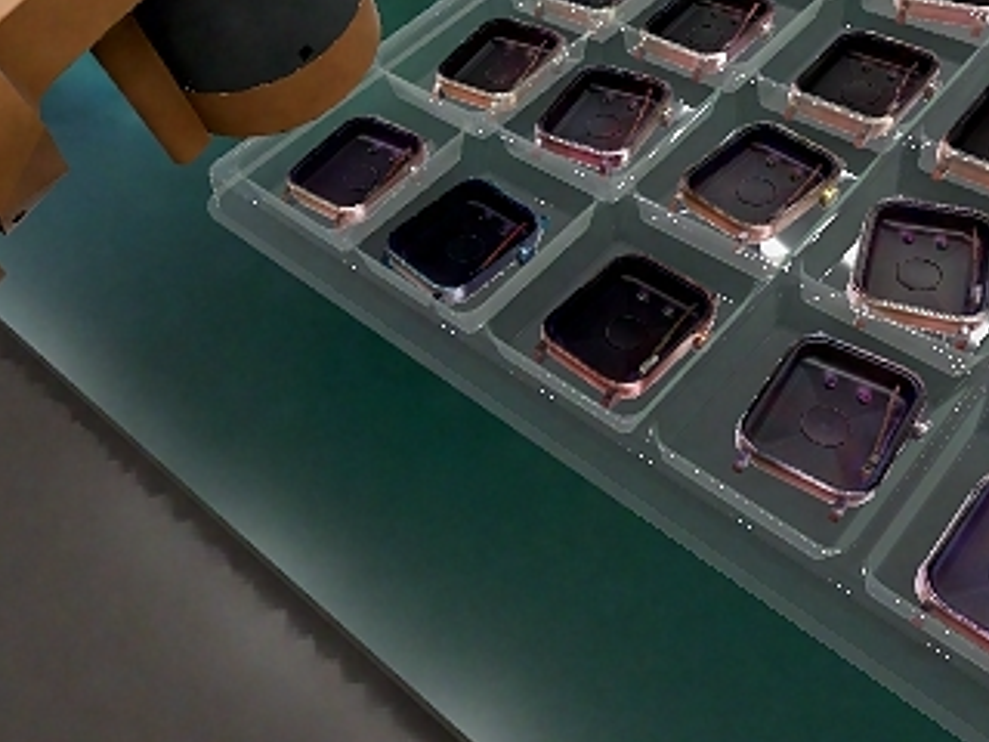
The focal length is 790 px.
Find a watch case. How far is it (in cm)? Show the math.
Pixel: (836, 449)
Edges: (760, 387), (895, 457)
Apparent size = √((895 - 760)² + (457 - 387)²) = 152 px
Actual size ≈ 3.7 cm
Distance = focal length · actual size / apparent size = 790 · 3.7 / 152 = 19.2 cm
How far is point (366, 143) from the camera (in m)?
0.294
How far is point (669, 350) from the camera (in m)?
0.219
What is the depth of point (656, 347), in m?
0.230
